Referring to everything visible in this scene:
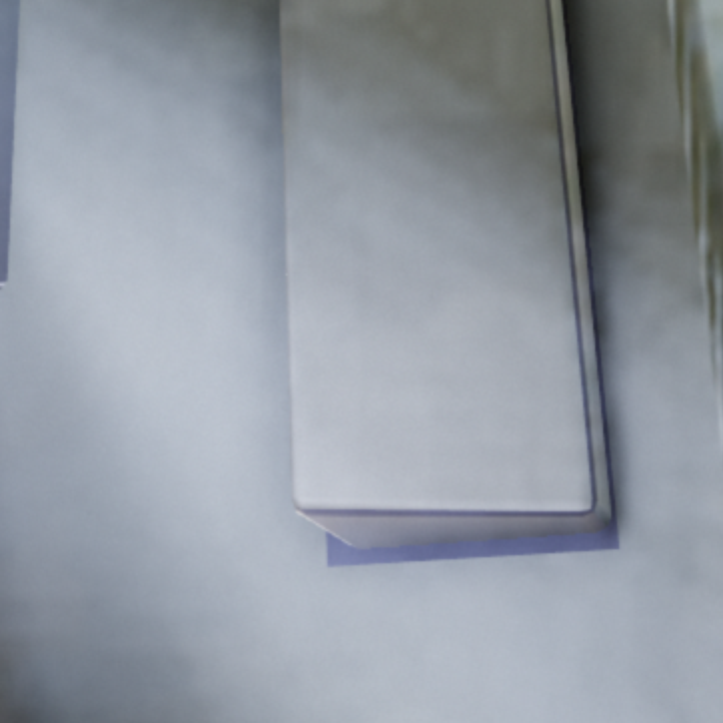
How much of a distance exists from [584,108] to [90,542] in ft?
0.158

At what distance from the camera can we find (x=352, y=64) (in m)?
0.073

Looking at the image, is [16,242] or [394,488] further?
[16,242]

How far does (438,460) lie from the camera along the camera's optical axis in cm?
6.6

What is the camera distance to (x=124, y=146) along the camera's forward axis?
0.296 feet

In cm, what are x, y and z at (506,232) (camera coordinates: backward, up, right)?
(-6.9, 0.8, 0.9)

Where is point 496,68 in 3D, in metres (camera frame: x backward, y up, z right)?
(-0.071, 0.019, 0.009)

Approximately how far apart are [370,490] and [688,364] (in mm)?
21

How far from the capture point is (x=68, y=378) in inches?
3.46

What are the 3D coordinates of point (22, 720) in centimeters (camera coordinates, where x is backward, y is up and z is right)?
(-8.4, -2.7, -2.6)

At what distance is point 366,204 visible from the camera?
2.78 inches

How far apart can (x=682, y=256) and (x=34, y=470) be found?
0.052 m

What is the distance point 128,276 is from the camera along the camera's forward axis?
0.087 metres

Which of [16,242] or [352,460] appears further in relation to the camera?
[16,242]

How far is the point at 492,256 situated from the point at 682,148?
1.4 centimetres

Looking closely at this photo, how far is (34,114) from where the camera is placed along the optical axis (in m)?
0.095

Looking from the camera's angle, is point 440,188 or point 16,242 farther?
point 16,242

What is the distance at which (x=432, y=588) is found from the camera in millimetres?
71

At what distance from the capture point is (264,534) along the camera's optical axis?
0.077 meters

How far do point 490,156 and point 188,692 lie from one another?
4.2 cm
